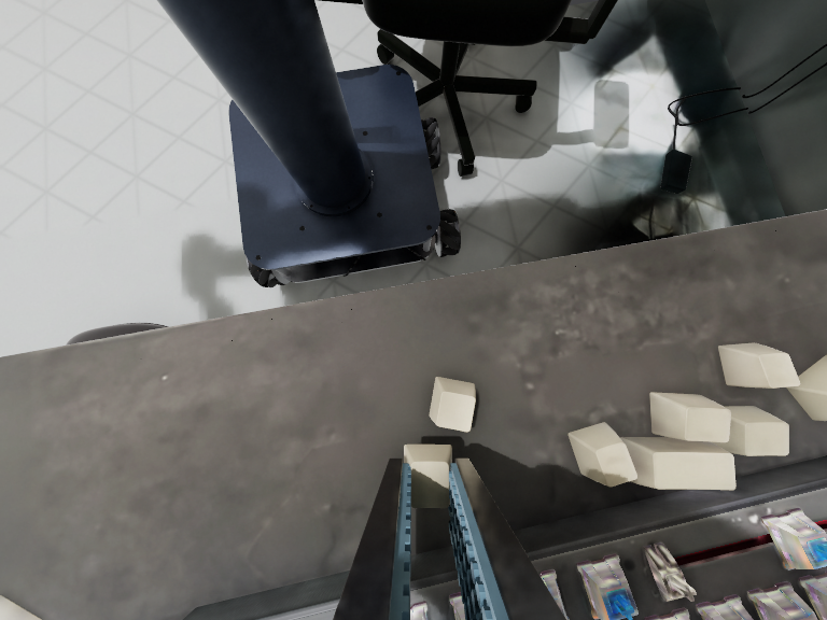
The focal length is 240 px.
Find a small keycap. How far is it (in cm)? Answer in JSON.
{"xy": [459, 414], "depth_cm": 9.9}
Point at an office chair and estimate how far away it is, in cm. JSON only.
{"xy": [540, 27], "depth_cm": 49.4}
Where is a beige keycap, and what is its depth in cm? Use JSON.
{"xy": [768, 369], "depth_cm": 10.1}
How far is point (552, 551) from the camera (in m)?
0.090
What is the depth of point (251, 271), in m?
0.691
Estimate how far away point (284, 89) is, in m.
0.303
